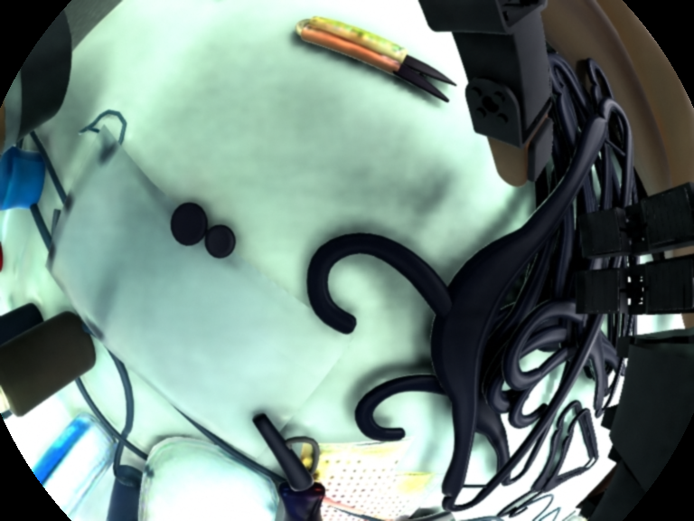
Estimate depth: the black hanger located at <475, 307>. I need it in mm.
I'd say 121 mm.
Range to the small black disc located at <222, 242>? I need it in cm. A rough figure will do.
About 12 cm from the camera.
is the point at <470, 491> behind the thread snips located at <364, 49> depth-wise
yes
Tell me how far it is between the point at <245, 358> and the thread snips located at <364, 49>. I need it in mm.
My estimate is 183 mm.
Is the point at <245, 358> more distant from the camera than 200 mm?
no
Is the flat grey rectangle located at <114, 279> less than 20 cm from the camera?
yes
